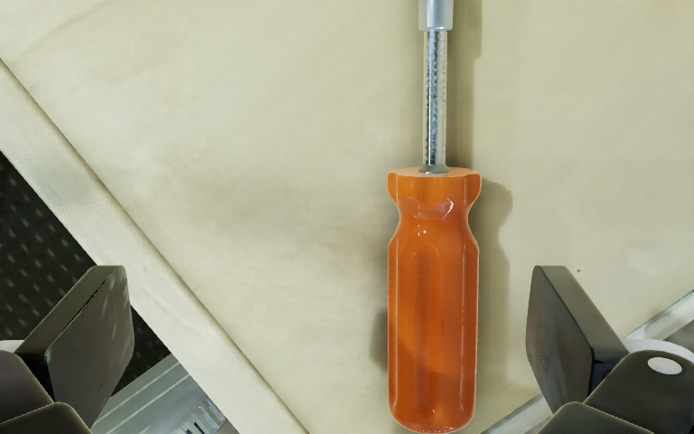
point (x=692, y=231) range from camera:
23 cm
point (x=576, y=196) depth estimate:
23 cm
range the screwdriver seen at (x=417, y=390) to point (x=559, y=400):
9 cm
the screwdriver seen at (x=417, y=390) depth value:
21 cm
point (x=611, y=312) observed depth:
24 cm
